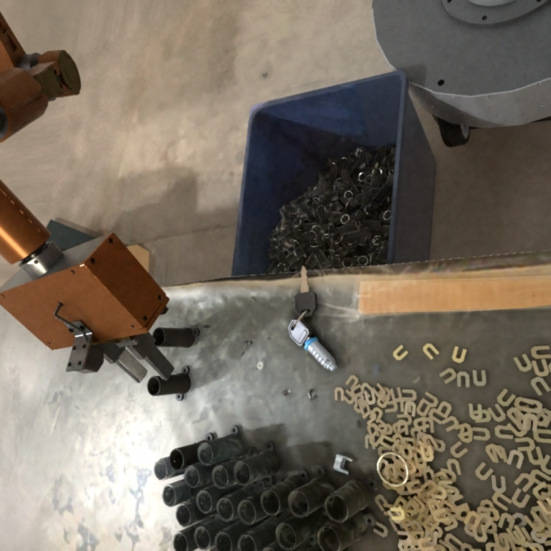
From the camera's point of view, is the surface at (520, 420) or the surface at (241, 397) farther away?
the surface at (241, 397)
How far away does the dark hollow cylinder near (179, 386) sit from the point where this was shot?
49.5 cm
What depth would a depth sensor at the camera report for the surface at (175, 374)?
52.5 cm
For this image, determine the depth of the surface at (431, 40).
87.6 cm
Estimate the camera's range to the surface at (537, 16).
77.1 cm
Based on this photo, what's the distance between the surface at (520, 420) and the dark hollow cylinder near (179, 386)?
33.6 cm
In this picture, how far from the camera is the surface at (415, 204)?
99.8 cm
